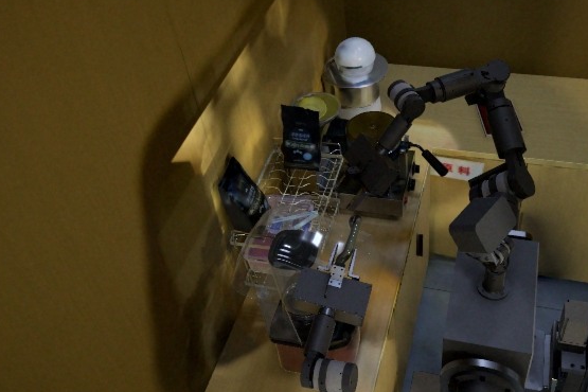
Question: How wide is the black coffee bag @ <294, 152> where the fingers would close on it?
Answer: 12 cm

Question: Which is closer to the camera if you compare the wooden cupboard @ <408, 304> and the black coffee bag @ <294, 152>?
Answer: the black coffee bag

